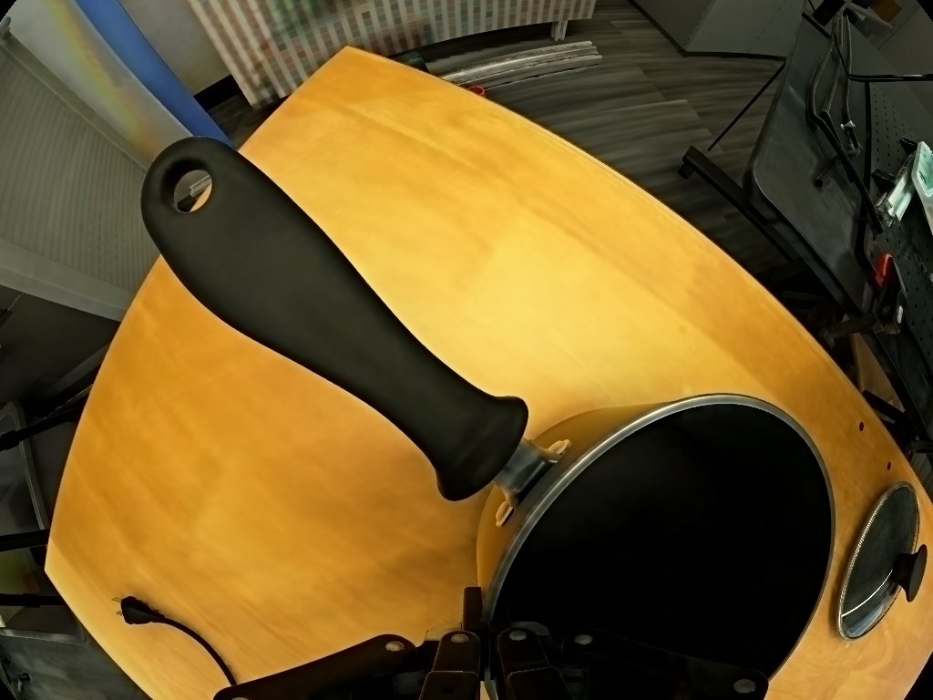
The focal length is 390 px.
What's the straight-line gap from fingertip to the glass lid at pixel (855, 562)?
about 0.347 m
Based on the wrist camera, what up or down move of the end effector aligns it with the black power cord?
0.089 m down
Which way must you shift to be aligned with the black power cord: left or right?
left
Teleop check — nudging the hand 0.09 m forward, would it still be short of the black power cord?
no
